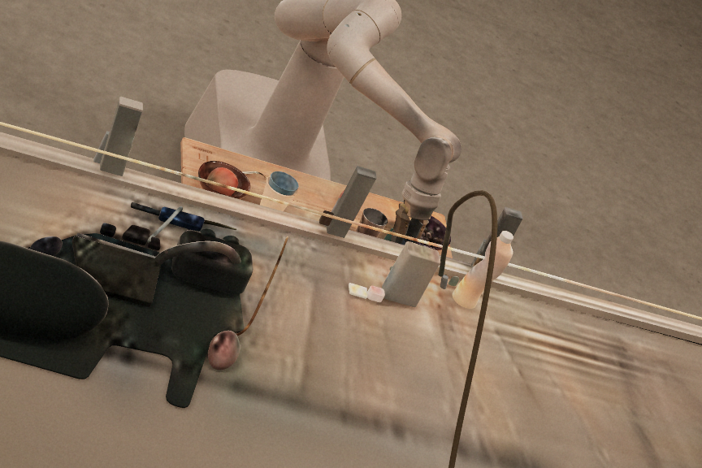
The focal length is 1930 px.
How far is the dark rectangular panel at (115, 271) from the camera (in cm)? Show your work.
Actual span: about 18.4 cm
Endpoints: (74, 258), (156, 284)
Span in pixels = sqrt((156 - 74)^2 + (284 - 258)^2) = 86 px
Distance = focal length * actual span / span in pixels = 1930 * 18.4 / 86 = 412.9 cm
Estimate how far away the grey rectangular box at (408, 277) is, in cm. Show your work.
Actual span: about 15.3 cm
Endpoints: (395, 302), (426, 247)
Span in pixels = sqrt((426 - 395)^2 + (302 - 247)^2) = 63 px
Distance = focal length * actual span / span in pixels = 1930 * 15.3 / 63 = 468.7 cm
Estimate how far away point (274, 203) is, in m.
5.147
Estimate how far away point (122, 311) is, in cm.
408.3
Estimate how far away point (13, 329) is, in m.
3.862
